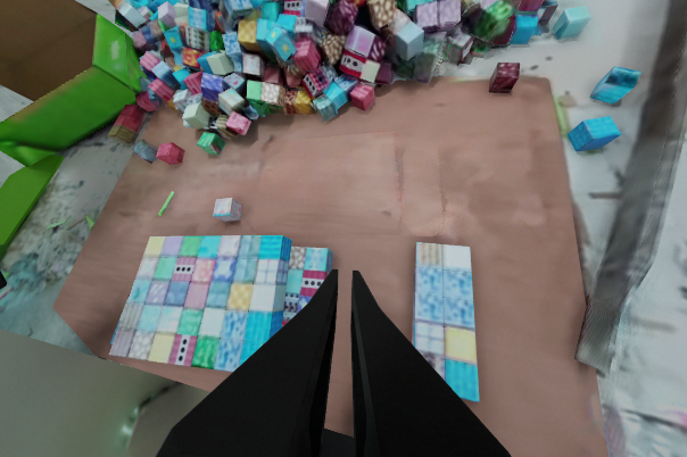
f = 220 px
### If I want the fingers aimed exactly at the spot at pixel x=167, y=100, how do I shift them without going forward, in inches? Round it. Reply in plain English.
Aiming the tool tip at the spot at pixel x=167, y=100 without moving forward requires 10 in to the left and 3 in up.

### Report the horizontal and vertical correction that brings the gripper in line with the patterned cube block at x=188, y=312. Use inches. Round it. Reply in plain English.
To point right at the patterned cube block at x=188, y=312, I need to shift 5 in to the left and 3 in down.

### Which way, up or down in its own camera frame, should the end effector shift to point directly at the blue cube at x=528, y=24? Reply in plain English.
In my own camera frame, to point at the blue cube at x=528, y=24 I have to go up.

